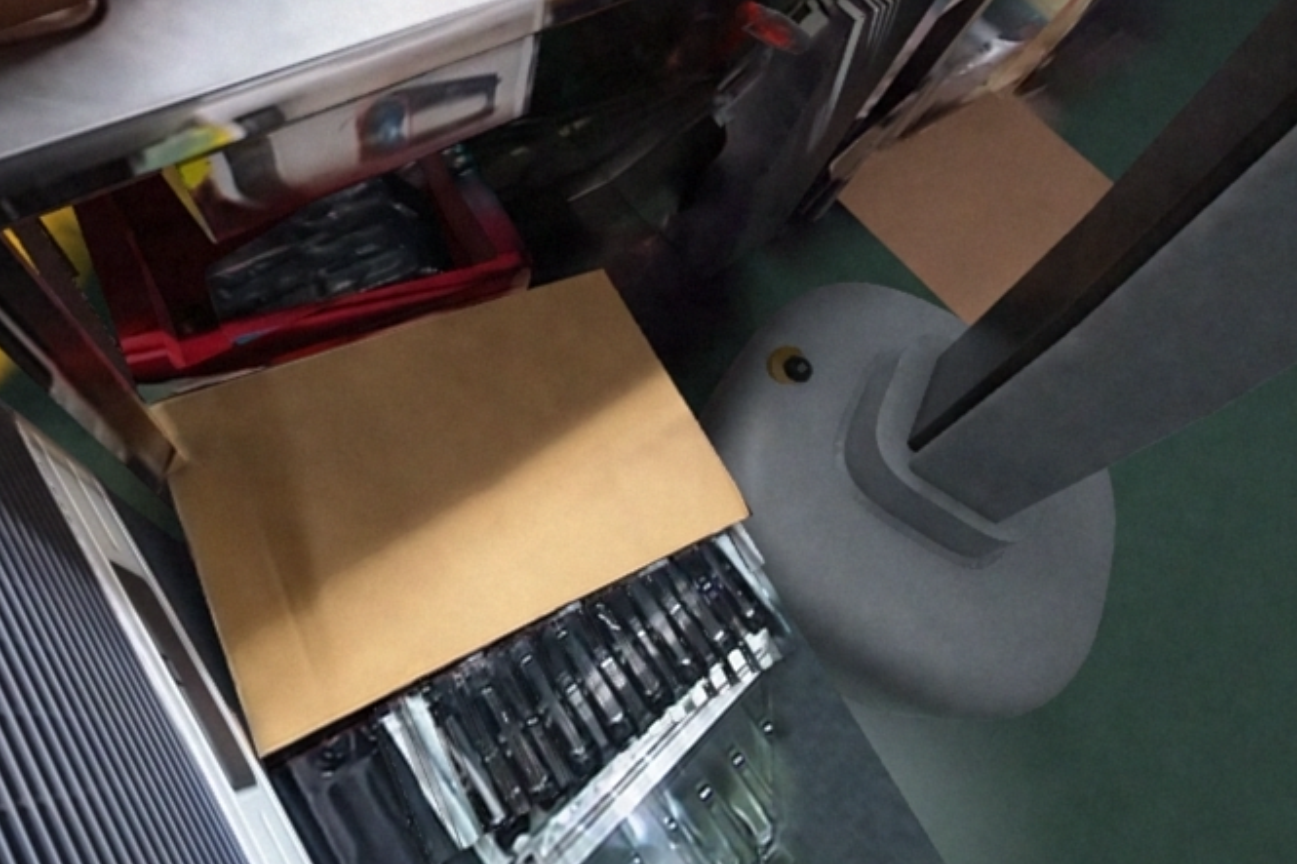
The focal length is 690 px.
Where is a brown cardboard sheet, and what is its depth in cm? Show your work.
Pixel: (455, 476)
Opposite edges: (200, 582), (657, 358)
Span in the image = √((657 - 200)² + (582 - 358)²) = 509 px
Actual span ≈ 49.3 cm
Distance from the camera = focal length · actual span / span in the image = 690 · 49.3 / 509 = 66.8 cm
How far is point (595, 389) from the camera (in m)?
0.742
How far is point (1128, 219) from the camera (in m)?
0.542
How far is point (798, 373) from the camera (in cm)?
89.3
